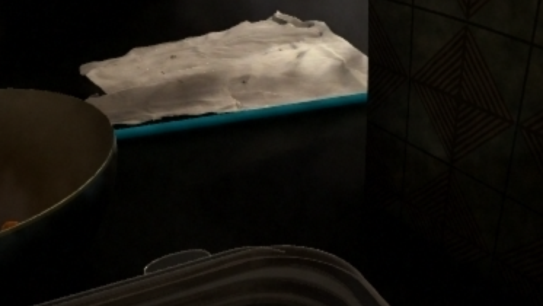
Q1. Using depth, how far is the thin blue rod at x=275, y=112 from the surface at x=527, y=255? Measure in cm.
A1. 19.2cm.

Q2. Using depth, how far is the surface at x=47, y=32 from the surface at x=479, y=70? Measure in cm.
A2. 41.2cm.

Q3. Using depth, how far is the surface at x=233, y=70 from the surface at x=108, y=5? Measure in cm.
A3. 19.8cm.

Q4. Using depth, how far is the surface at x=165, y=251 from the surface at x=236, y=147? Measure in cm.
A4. 9.6cm.

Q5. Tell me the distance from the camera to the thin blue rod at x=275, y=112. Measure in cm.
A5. 39.5cm.

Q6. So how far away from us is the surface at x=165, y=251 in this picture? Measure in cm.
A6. 29.0cm.

